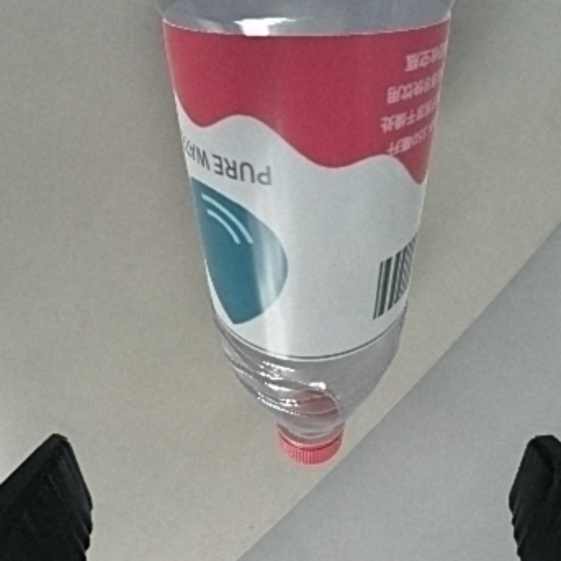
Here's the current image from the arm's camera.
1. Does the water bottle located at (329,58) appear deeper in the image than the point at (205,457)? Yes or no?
no
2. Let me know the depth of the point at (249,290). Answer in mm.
Roughly 124 mm.
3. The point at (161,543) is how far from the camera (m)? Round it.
The point at (161,543) sits about 0.31 m away.
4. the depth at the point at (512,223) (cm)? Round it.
Somewhere near 23 cm.
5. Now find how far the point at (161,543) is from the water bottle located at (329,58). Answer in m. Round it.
Roughly 0.33 m.
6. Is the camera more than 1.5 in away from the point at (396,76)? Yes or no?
yes
